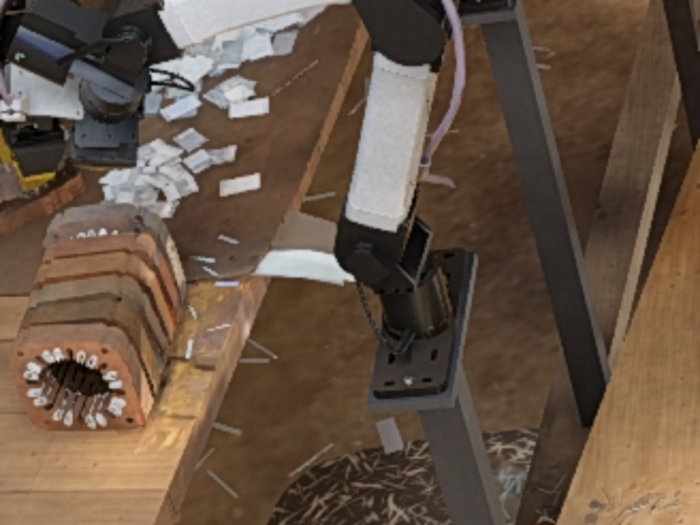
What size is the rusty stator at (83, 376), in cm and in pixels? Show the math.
True size ≈ 12.5 cm
Opposite edges: (15, 379), (144, 375)
Apparent size = √((144 - 15)² + (379 - 375)²) = 129 px
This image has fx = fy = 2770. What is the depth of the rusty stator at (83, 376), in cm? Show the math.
Distance = focal length · true size / apparent size = 2770 · 12.5 / 129 = 268.4 cm
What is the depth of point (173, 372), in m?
2.687
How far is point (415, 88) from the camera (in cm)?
238.8
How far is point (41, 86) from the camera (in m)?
2.578
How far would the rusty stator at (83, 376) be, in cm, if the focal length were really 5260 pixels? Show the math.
Distance = focal length · true size / apparent size = 5260 · 12.5 / 129 = 509.7 cm
